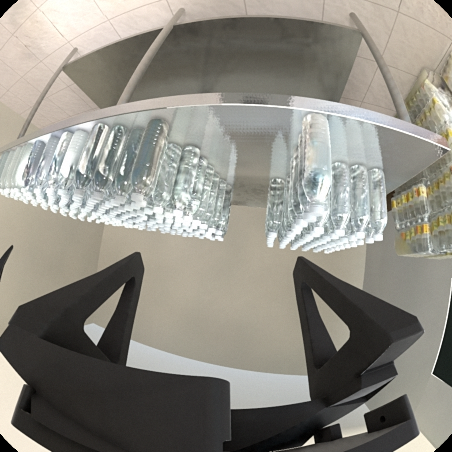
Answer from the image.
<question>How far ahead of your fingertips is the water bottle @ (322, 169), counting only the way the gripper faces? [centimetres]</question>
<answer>25</answer>
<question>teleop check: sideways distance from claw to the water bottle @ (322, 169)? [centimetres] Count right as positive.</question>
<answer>+18</answer>
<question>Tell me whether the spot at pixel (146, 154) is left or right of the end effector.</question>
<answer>left</answer>
